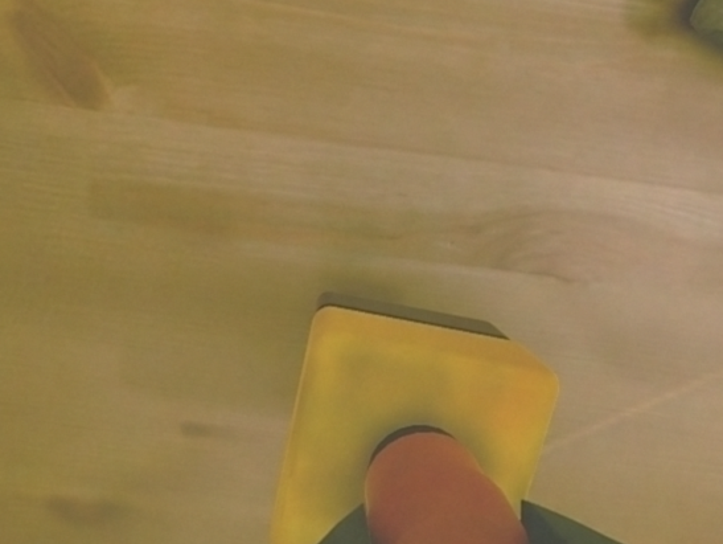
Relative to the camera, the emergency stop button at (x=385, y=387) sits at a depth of 0.15 metres.
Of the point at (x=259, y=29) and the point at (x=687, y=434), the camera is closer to the point at (x=259, y=29).
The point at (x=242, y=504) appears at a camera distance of 0.27 metres.
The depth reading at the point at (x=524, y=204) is 0.26 metres.
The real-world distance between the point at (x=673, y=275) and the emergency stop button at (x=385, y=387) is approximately 0.18 metres.
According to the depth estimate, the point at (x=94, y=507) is 0.27 metres from the camera.
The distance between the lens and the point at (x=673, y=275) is 0.27 metres.
